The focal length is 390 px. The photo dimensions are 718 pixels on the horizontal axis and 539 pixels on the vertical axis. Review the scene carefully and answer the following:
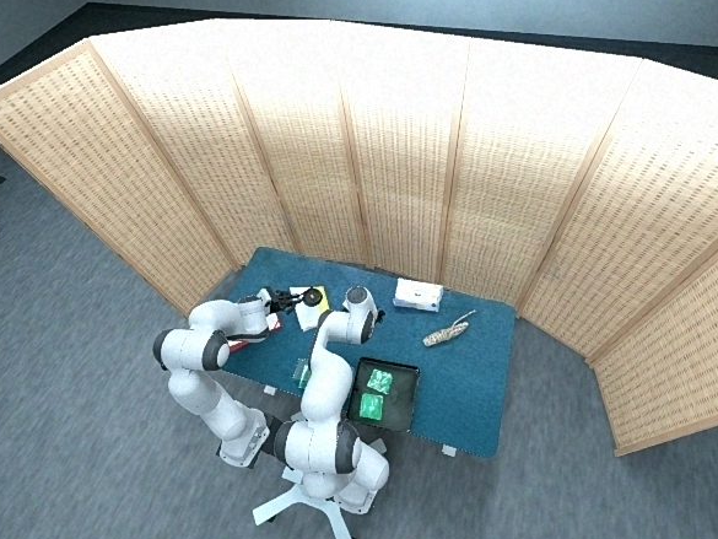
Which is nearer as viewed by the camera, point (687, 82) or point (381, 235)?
point (687, 82)

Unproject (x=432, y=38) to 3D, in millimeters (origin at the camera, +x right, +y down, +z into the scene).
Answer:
(253, -791, 1300)

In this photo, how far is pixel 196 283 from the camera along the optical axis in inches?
105.74

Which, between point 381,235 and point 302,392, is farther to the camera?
point 381,235

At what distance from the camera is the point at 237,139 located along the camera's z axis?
198.5cm

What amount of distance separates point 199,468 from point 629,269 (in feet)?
8.068

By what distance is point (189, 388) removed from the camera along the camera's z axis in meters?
1.125

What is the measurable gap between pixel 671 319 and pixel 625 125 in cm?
86.2

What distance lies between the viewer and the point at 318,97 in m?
1.697

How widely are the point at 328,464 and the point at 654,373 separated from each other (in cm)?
160.2

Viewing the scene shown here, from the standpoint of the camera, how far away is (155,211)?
84.74 inches

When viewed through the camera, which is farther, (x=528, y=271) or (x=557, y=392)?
(x=557, y=392)

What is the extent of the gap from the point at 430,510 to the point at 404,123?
6.342 feet

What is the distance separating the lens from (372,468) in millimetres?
1178

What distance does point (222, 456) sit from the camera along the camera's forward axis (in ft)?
5.251

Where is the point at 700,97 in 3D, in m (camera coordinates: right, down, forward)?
(0.972, -0.490, 1.069)

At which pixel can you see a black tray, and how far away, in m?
[399, 391], 1.667 m

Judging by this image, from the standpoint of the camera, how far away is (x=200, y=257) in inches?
102.33
